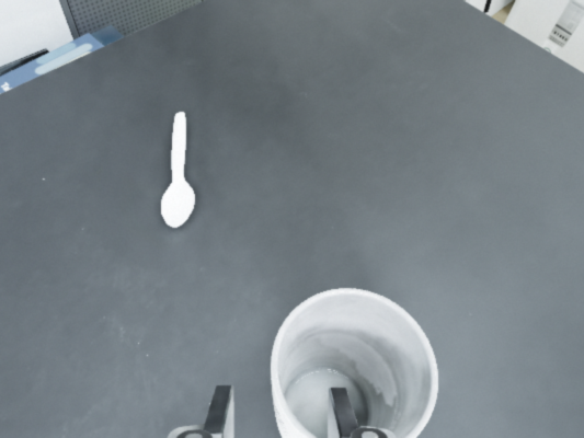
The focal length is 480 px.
Operator: From this vantage point, how far off is the white spoon at x=180, y=193, in cm?
Robot: Around 44 centimeters.
Operator: Work out how far the spot at x=29, y=76 is from the camera's viewpoint. Use cm.
Robot: Around 81 centimeters.
Operator: What margin of depth does the spot at x=330, y=33 have over the spot at x=256, y=221, in cm?
Robot: Around 15 centimeters.
Operator: depth from camera for the spot at x=30, y=329
Use cm.
Robot: Around 37 centimeters.
Operator: Can you estimate how far the white spoon at x=180, y=193 is from the spot at x=330, y=33, in cm?
Robot: Around 29 centimeters.
Operator: What's the distance to the spot at x=533, y=145 from the camera position, in cm?
Robot: Around 51 centimeters.
